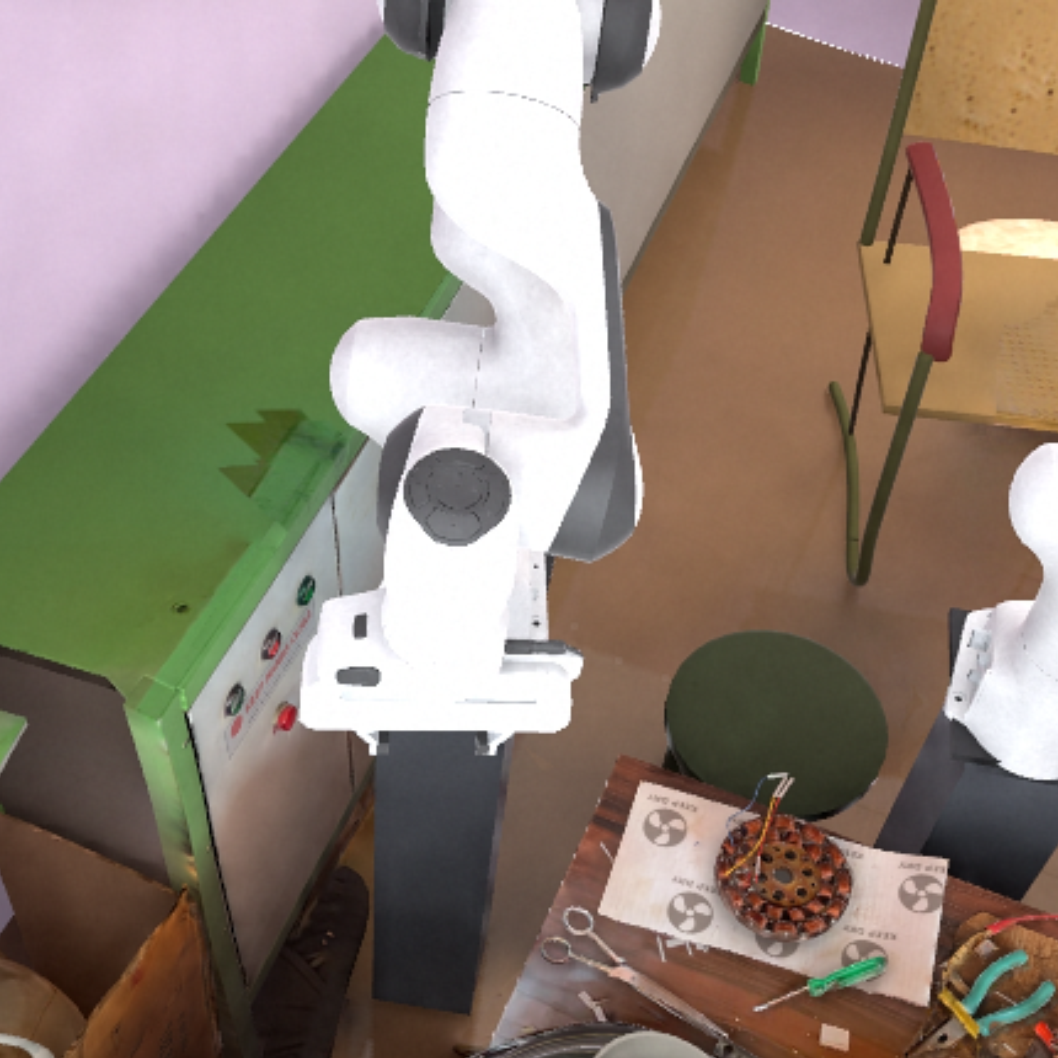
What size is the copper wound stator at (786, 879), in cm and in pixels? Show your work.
Physical size ≈ 13.2 cm
Edges: (721, 847), (846, 909)
Size in pixels = sqrt((846 - 721)^2 + (909 - 847)^2) = 140 px
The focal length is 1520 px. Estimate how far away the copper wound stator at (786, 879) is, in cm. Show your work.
Distance = focal length * physical size / size in pixels = 1520 * 13.2 / 140 = 143.3 cm
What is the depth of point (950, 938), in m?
1.461
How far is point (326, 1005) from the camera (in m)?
2.100
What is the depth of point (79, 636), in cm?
143.9
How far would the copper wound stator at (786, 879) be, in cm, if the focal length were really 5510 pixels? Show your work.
Distance = focal length * physical size / size in pixels = 5510 * 13.2 / 140 = 519.5 cm
